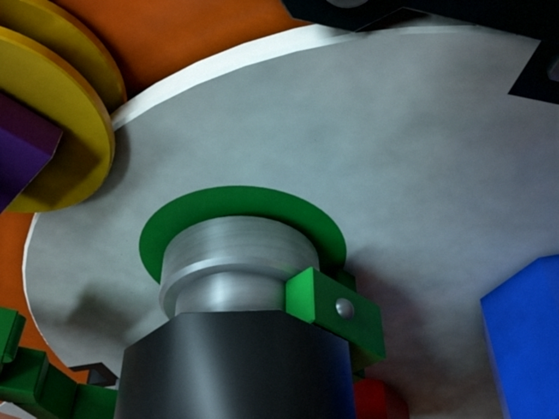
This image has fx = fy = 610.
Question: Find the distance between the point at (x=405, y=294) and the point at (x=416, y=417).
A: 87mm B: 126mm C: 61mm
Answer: C: 61mm

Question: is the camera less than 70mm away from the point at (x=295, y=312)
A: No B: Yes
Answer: A: No

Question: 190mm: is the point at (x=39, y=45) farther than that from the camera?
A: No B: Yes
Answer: A: No

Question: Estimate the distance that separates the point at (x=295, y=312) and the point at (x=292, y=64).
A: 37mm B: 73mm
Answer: A: 37mm

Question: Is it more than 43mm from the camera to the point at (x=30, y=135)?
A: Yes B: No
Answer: A: Yes

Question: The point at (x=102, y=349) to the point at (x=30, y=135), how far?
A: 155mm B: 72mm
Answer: B: 72mm

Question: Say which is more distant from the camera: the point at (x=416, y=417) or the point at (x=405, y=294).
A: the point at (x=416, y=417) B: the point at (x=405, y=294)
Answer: A: the point at (x=416, y=417)

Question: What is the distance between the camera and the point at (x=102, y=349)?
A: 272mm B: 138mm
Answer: B: 138mm

